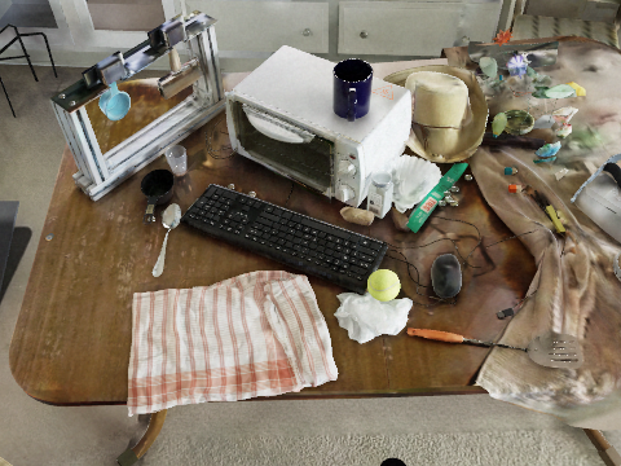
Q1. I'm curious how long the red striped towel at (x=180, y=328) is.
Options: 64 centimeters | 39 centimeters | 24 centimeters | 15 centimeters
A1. 39 centimeters

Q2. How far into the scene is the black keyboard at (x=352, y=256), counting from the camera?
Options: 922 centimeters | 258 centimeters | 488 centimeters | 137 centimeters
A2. 137 centimeters

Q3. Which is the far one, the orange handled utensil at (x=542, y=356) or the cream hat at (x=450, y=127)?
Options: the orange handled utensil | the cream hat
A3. the cream hat

